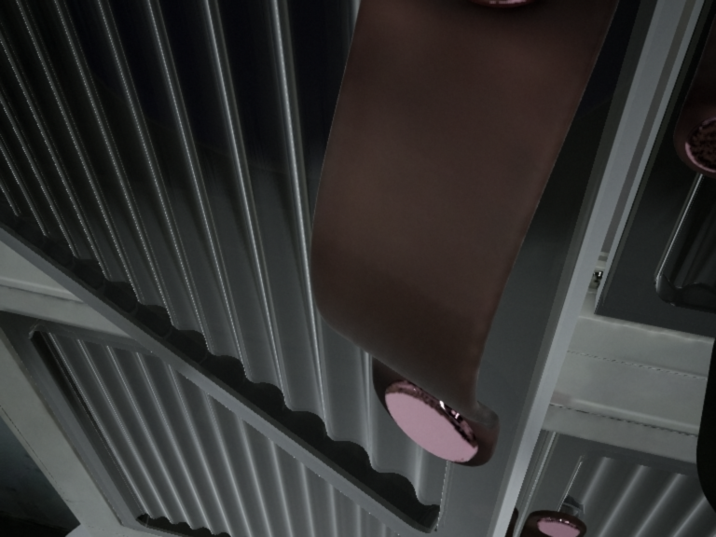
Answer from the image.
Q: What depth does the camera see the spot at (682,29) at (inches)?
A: ~13.2 in.
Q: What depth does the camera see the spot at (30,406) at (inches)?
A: ~13.6 in.
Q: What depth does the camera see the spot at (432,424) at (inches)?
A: ~4.5 in.
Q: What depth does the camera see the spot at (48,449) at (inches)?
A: ~15.0 in.
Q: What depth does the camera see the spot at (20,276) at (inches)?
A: ~10.3 in.
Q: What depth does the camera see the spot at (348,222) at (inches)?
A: ~3.0 in.
